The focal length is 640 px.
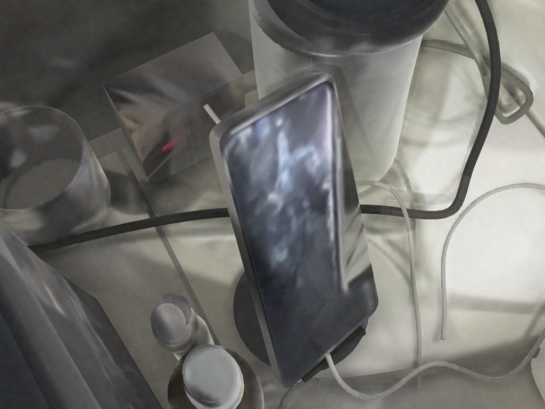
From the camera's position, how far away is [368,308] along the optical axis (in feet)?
1.339

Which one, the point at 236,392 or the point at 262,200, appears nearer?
the point at 236,392

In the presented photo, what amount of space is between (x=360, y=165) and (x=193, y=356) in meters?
0.202

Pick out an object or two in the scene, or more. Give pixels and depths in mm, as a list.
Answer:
- black smartphone [301, 276]: 359 mm
- grey looped cord [480, 60]: 441 mm
- black power cord [493, 83]: 423 mm

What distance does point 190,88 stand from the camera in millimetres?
426

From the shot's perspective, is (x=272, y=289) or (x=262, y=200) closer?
(x=262, y=200)

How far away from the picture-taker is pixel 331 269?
373 millimetres

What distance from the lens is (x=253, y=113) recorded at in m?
0.295

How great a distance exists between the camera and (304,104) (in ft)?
1.018

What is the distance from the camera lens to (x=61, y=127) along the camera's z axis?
0.447m

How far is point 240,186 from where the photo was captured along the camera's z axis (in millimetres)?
307

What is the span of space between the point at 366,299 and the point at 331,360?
0.044 m

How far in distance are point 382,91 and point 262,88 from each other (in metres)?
0.075

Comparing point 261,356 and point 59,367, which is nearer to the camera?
point 59,367

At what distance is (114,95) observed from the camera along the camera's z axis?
1.390ft

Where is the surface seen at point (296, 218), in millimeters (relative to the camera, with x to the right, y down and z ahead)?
(13, 7, 339)

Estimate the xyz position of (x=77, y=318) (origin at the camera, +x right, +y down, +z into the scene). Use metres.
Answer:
(-0.105, 0.061, 0.345)

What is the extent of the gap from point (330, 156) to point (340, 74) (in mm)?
44
